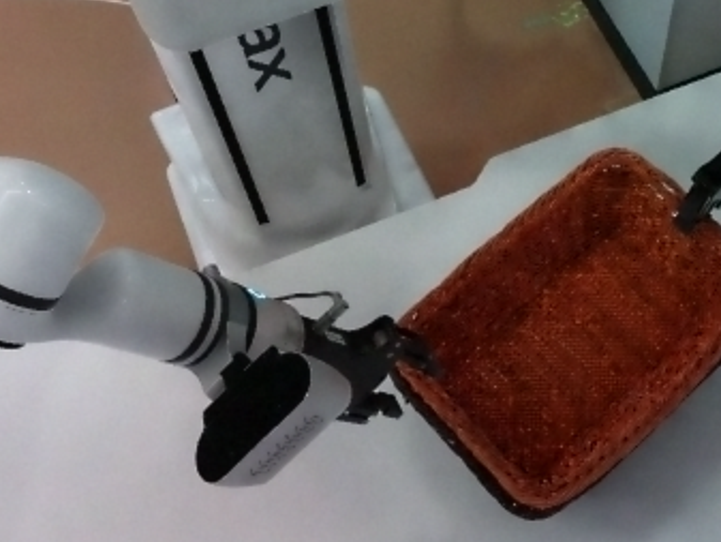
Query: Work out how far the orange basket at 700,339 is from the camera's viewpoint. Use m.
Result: roughly 0.89 m
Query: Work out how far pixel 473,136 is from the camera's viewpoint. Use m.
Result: roughly 2.02 m
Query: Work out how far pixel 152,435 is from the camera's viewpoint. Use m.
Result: roughly 1.00 m
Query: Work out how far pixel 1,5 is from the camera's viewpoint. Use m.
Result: roughly 2.36 m
